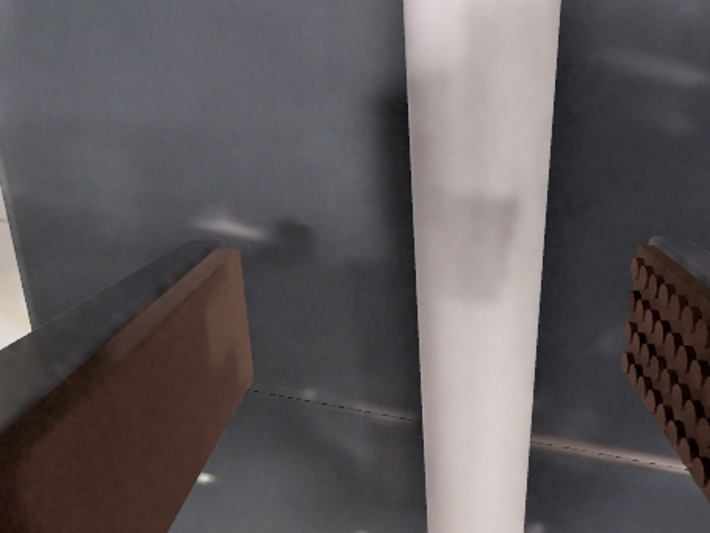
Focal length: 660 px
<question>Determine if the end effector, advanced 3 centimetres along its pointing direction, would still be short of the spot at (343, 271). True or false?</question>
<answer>True</answer>
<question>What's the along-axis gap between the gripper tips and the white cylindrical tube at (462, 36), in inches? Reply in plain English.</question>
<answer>Moving straight along its axis, the tool tip reaches the level of the white cylindrical tube at (462, 36) after 0.7 inches.</answer>
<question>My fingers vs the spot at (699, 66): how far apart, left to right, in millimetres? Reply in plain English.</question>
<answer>The left/right displacement of the spot at (699, 66) relative to the tool tip is 52 millimetres right.</answer>
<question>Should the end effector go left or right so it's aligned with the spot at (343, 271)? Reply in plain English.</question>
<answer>Aligning the TCP with the spot at (343, 271) requires a shift to the left.</answer>
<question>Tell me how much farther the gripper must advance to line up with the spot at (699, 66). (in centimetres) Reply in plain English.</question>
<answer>The spot at (699, 66) lies ahead of the gripper tips, along the gripper axis, by 4.0 centimetres.</answer>
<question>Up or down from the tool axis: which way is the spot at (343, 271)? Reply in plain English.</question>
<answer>In the gripper's frame, pointing straight at the spot at (343, 271) requires the gripper to move down.</answer>
